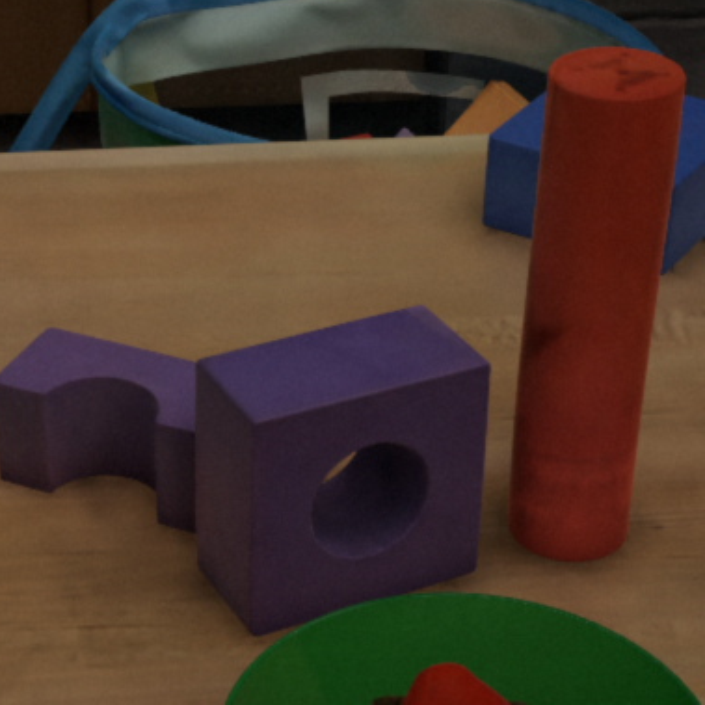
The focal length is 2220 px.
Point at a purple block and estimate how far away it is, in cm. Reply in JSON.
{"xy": [335, 527], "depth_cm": 65.8}
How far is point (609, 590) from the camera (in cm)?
65.9
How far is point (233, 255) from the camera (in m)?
0.844
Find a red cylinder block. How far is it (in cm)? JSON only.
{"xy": [609, 346], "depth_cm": 63.2}
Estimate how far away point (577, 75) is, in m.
0.607
